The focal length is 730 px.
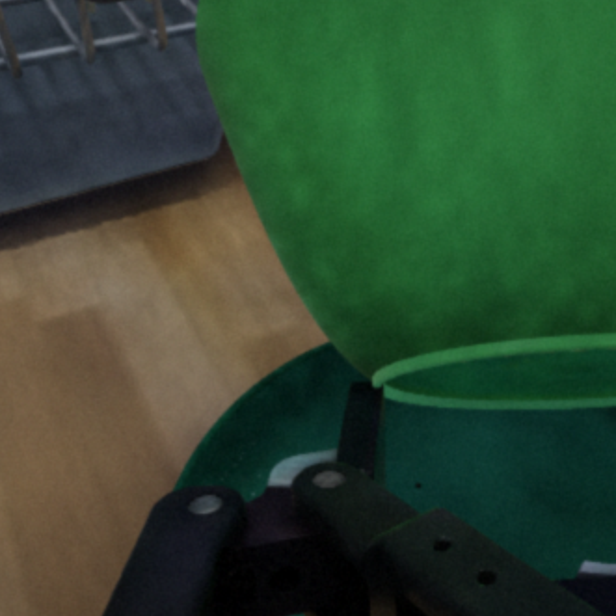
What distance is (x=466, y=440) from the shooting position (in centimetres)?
24.7

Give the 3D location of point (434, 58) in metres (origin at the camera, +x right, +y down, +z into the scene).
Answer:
(0.018, -0.035, 0.106)

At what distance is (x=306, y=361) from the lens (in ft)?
0.833

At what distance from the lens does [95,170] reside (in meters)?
0.350

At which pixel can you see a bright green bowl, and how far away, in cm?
[609,144], 9.9 cm

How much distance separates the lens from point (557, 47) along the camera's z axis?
0.098 m

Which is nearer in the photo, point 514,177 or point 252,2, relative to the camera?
point 514,177

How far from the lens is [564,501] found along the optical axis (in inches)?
8.90

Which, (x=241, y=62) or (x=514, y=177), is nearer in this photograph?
(x=514, y=177)

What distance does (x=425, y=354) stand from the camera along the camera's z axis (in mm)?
127

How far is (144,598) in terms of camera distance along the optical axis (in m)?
0.091

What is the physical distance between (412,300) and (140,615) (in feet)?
0.205

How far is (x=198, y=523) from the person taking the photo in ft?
0.347

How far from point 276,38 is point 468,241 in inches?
1.83

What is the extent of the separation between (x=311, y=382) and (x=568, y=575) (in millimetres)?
108

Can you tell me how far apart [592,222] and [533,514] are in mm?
148

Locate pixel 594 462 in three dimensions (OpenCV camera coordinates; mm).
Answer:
(98, 53, 236)
